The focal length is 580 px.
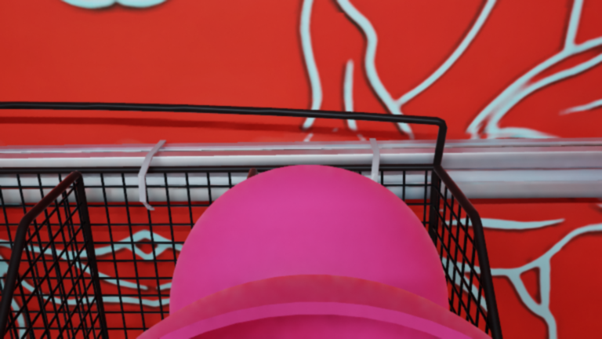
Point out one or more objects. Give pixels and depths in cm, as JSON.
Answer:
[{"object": "black wire basket", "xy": [27, 222], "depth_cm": 28.0}]

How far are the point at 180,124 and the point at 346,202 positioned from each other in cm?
24.7

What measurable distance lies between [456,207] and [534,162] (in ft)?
0.21

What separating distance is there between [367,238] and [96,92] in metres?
0.28

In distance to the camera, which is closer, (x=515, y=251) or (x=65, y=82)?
(x=65, y=82)

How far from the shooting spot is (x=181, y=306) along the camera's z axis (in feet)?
0.50

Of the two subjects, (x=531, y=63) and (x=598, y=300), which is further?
(x=598, y=300)

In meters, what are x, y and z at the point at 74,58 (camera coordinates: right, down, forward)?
(-0.143, -0.070, 0.367)

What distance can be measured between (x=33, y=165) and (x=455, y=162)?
0.842 feet

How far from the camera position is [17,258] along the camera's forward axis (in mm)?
271

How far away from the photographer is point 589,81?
0.36 m

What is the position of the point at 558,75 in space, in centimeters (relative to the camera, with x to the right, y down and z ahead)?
(16.0, -5.8, 36.0)

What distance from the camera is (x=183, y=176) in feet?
1.20

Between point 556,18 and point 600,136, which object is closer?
point 556,18

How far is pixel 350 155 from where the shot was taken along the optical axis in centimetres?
34.8

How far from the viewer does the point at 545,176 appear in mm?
357

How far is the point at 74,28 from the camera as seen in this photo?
14.19 inches

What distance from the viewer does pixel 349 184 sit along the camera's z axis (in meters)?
0.16
